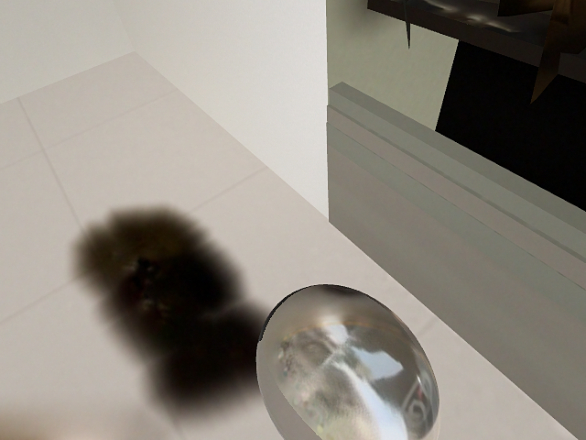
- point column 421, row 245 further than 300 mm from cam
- Yes
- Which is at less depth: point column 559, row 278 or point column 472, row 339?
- Point column 559, row 278 is closer.
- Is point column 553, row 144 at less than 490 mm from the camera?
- No
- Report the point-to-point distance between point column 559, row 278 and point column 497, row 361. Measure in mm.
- The distance is about 268 mm.
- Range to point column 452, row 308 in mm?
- About 646 mm.
